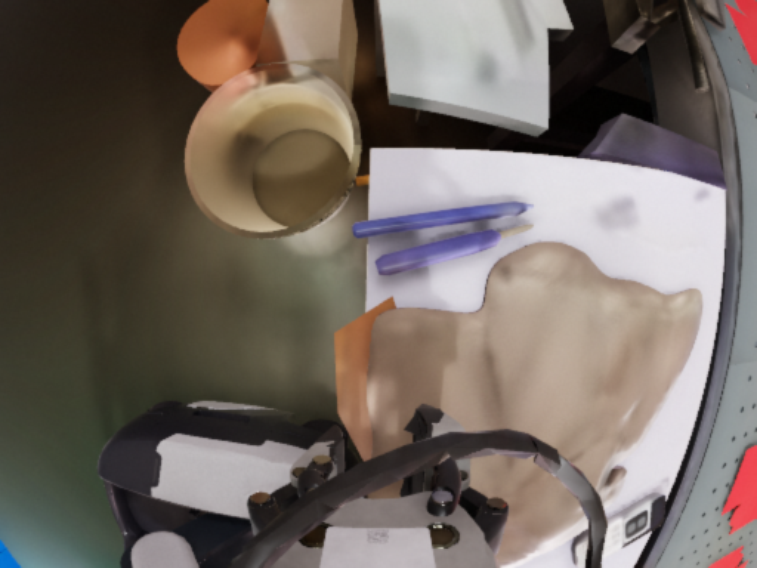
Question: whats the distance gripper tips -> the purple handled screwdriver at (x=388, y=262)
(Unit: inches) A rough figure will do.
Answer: 4

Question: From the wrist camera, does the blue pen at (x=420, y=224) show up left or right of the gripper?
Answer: right

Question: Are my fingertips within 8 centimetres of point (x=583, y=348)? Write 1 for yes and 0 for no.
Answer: 0

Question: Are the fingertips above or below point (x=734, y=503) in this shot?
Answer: above

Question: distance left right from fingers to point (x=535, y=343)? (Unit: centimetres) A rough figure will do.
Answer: right: 10

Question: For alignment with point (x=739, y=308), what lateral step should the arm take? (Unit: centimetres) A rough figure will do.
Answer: right: 31

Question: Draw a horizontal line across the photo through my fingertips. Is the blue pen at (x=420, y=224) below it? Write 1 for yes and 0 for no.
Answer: 0

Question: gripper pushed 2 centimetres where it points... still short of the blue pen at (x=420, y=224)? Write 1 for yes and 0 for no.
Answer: 0

